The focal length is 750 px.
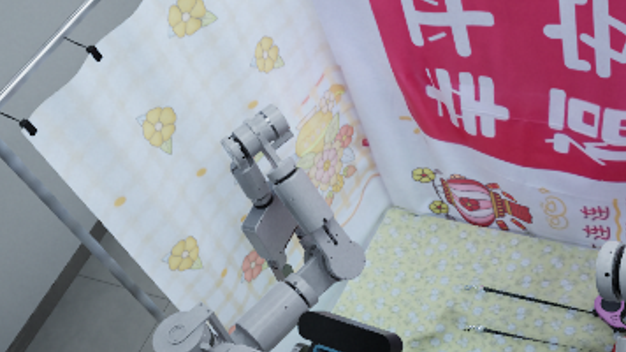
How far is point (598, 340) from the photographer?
1.722m

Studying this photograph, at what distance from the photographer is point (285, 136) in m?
1.519

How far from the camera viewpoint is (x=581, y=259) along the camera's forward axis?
6.157 ft

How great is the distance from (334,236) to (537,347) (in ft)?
1.989

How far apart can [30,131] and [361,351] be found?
64.6 cm

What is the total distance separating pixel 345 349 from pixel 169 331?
46.6 cm

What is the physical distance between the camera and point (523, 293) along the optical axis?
186.9cm

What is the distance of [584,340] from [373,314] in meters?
0.536

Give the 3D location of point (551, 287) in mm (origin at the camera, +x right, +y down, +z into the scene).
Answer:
(596, 280, 1853)

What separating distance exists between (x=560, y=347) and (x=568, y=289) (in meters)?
0.162

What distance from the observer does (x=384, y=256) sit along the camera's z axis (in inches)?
82.30

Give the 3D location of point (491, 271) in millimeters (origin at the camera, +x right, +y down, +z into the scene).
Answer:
(466, 251, 1940)

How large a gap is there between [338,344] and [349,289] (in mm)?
999

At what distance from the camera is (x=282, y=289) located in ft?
5.040

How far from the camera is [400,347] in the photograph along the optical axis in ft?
3.422

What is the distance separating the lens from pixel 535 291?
1.861 metres

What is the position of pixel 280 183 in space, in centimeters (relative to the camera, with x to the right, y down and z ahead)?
(-6.5, 1.7, 149.8)

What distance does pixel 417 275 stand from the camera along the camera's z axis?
201.0cm
